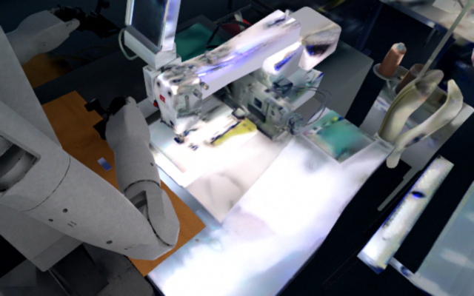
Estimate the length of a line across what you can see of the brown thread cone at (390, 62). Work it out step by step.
Physical size ≈ 14.8 cm
Opposite edges: (383, 74), (403, 44)
Size in the image = √((403 - 383)² + (74 - 44)²) = 36 px
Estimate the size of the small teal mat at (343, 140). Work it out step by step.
Physical size ≈ 20.5 cm
Opposite edges: (318, 120), (358, 152)
Size in the image = √((358 - 318)² + (152 - 120)²) = 51 px
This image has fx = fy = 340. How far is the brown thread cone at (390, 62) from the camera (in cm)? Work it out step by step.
Depth = focal length · physical size / size in the image = 340 · 14.8 / 36 = 139.8 cm
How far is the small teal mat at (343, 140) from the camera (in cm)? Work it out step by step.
Depth = focal length · physical size / size in the image = 340 · 20.5 / 51 = 136.7 cm
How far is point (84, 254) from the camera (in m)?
1.256
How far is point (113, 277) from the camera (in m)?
1.592
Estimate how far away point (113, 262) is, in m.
1.634
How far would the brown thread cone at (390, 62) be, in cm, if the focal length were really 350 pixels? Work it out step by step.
Depth = focal length · physical size / size in the image = 350 · 14.8 / 36 = 143.9 cm
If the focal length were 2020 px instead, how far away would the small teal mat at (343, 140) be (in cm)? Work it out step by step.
Depth = focal length · physical size / size in the image = 2020 · 20.5 / 51 = 812.0 cm
